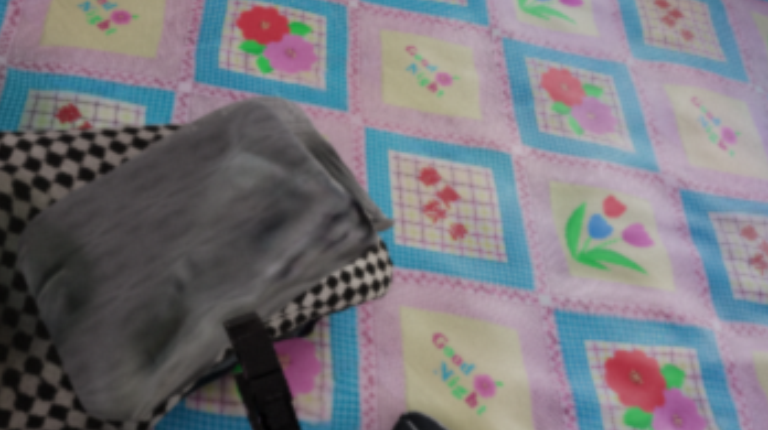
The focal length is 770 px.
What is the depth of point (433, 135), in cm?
109.1
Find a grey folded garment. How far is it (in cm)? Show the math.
Position in the image: (235, 215)
Endpoints: (54, 343), (326, 141)
Size in pixels = √((326 − 54)² + (343 − 141)²) = 339 px
Physical size ≈ 31.4 cm
Depth = focal length × physical size / size in pixels = 770 × 31.4 / 339 = 71.3 cm
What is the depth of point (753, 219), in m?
1.129
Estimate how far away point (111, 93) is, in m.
1.001
